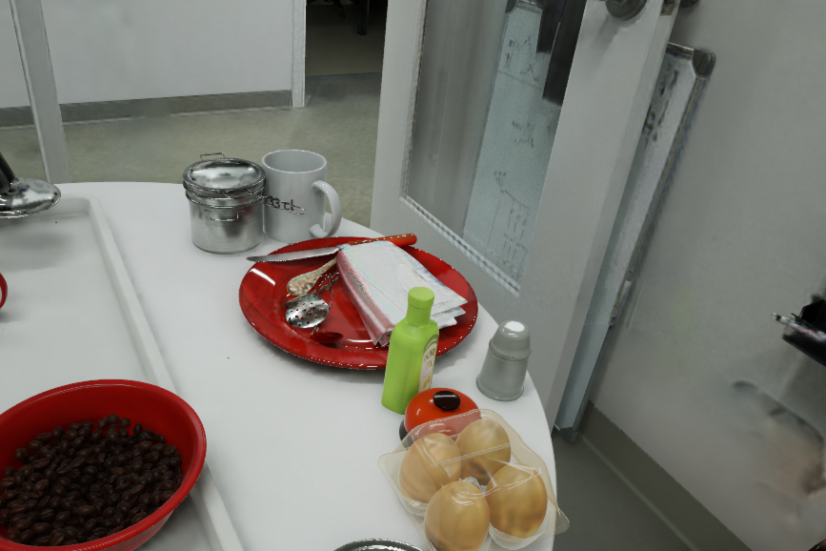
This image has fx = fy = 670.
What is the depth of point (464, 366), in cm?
66.9
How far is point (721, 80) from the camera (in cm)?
116.5
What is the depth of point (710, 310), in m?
1.269
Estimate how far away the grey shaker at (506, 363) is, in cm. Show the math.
True span ≈ 7.8 cm
Edges: (494, 400), (520, 322)
Span in pixels = √((520 - 494)² + (400 - 322)²) = 82 px
Distance = focal length · true span / span in pixels = 670 · 7.8 / 82 = 63.7 cm
